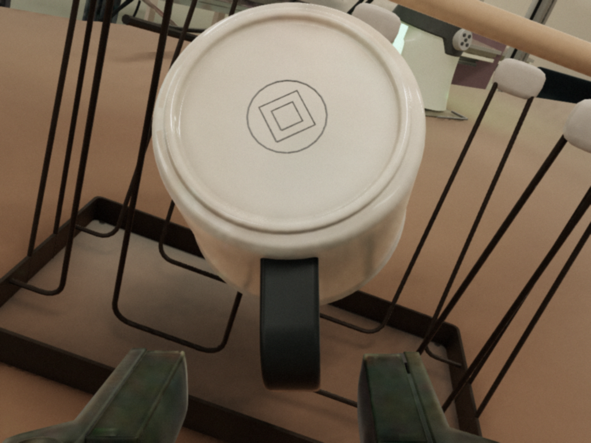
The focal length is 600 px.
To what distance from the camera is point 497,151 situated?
2.837ft

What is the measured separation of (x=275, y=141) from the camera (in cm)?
17.9

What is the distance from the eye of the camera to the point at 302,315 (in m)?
0.172

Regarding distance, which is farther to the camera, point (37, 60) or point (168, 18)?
point (37, 60)

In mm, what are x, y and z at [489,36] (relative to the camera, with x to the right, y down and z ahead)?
(73, -69, 225)

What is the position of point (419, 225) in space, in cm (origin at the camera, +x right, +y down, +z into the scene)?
(10.7, 0.3, 51.8)

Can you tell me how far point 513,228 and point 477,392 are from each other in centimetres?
29.9

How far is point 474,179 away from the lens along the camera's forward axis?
698 mm

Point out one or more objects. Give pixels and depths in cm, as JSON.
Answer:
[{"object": "black wire rack", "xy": [75, 301], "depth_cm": 28.5}, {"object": "white mug", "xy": [281, 137], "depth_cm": 17.9}]

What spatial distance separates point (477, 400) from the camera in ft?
1.070

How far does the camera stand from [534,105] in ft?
4.635

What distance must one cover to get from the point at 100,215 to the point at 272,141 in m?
0.205

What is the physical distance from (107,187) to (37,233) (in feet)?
0.250

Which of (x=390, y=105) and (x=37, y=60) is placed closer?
(x=390, y=105)

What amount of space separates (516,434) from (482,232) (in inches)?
10.60

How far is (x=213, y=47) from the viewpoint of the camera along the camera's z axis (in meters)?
0.188

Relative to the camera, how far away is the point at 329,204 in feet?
0.566

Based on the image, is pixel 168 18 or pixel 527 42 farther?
pixel 527 42
